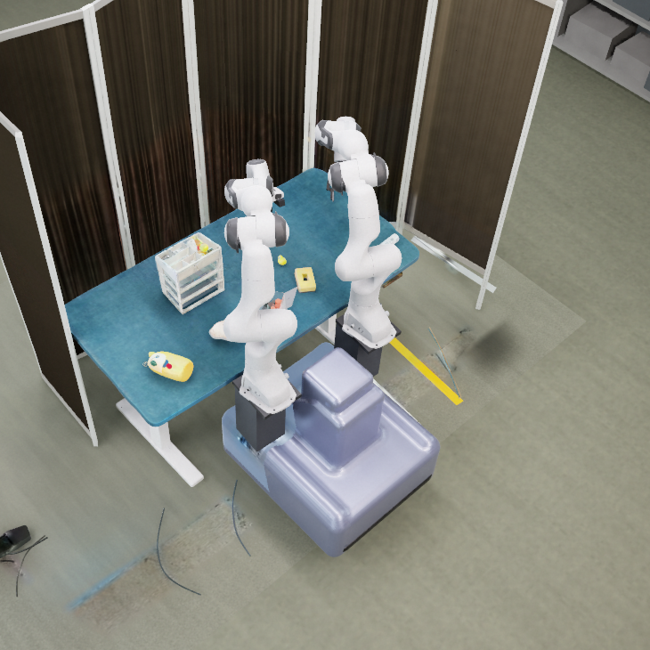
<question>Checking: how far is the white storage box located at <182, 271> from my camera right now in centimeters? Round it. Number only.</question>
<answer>367</answer>
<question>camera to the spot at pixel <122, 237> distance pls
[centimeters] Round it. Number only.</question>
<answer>422</answer>
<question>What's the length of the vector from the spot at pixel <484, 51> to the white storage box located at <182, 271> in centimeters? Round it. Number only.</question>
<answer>150</answer>
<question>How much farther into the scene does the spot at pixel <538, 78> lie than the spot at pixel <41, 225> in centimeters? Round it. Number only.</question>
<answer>58</answer>
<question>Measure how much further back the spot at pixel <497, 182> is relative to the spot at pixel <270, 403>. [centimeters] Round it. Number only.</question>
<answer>75</answer>
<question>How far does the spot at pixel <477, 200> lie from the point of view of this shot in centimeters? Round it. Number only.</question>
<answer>444</answer>
